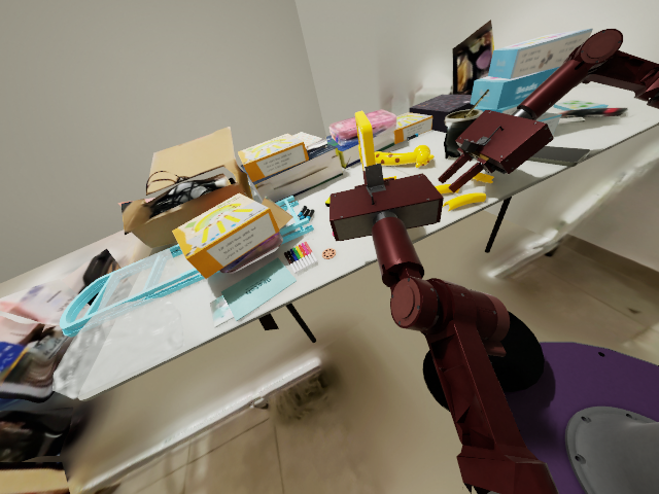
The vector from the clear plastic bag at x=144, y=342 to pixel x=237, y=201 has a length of 35.4 cm.
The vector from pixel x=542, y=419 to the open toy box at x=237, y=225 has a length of 84.6 cm.
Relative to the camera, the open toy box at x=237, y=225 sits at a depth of 42.7 cm.
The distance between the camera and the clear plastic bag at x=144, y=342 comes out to 39.4 cm.
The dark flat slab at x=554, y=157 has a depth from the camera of 51.3 cm.
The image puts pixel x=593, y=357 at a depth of 54.4 cm.
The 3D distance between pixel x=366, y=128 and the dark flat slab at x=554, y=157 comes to 53.5 cm.
